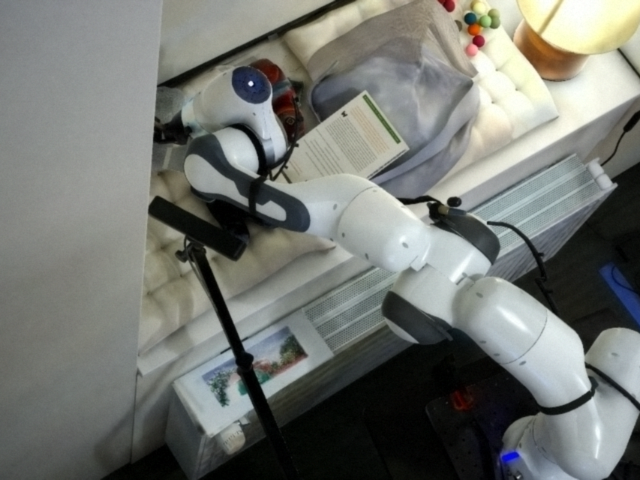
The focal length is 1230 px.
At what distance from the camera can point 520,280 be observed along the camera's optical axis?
10.526 ft

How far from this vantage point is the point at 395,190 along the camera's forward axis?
2.346m

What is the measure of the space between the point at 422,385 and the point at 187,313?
45.3 centimetres

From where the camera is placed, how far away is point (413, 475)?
2.191 metres

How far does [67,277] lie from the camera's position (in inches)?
62.71

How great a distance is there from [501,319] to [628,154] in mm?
1565

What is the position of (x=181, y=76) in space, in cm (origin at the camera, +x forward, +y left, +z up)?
(237.0, 26.6, 31.5)

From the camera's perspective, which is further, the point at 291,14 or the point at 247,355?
the point at 291,14

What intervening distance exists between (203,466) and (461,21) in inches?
42.66

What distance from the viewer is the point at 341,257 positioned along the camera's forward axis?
2.336 metres

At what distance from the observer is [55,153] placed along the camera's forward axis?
1.267 meters

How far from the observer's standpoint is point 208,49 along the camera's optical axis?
2.338m

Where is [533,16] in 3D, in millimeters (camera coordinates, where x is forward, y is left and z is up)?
(2365, -413, 432)

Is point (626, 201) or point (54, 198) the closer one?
point (54, 198)

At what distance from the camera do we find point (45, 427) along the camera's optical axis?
2.161m

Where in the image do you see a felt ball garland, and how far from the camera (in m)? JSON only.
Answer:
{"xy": [471, 18], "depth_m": 2.460}

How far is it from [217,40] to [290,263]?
17.49 inches

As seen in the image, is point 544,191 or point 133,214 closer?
point 133,214
